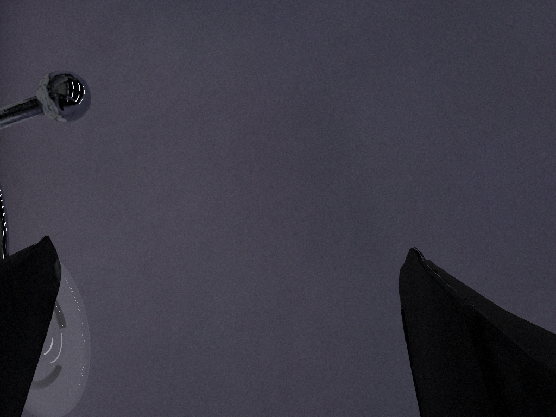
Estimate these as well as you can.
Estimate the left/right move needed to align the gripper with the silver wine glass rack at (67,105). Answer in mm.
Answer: Estimate: 47 mm to the left.
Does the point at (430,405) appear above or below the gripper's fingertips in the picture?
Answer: In the picture, the point at (430,405) is below the gripper's fingertips.
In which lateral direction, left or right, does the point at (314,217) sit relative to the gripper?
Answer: Pretty sure it's right.
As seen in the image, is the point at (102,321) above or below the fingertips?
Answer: In the image, the point at (102,321) is below the fingertips.
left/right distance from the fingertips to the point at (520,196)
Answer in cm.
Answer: Approximately 21.5 cm to the right.
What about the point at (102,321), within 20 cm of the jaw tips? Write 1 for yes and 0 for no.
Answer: 0
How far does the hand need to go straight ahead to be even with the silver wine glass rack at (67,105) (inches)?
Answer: About 1.7 in, forward only.
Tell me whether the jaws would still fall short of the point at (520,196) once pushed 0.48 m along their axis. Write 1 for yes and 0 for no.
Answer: 0
